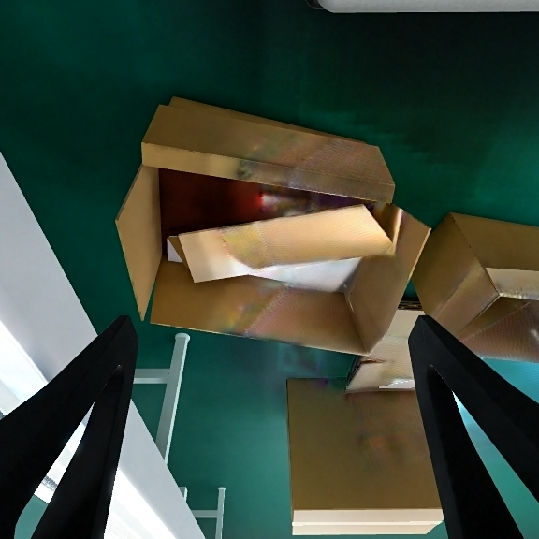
measured depth of the brown cardboard box seen at (240, 230)	25.2 in
width of the brown cardboard box seen at (240, 230) in scene	19.9 in
